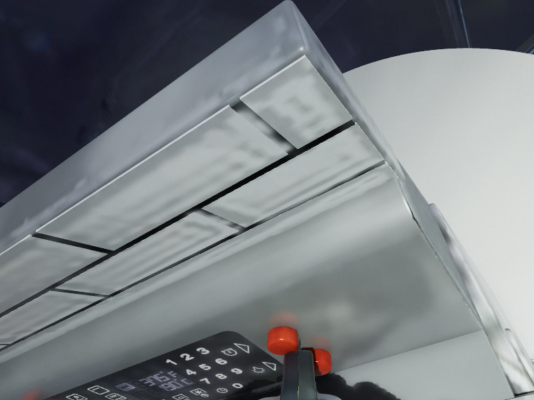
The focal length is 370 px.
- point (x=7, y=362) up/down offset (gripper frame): down 2.5 cm
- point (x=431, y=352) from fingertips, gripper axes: right 6.5 cm / up 0.4 cm / forward 1.0 cm
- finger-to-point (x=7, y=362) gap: 18.1 cm
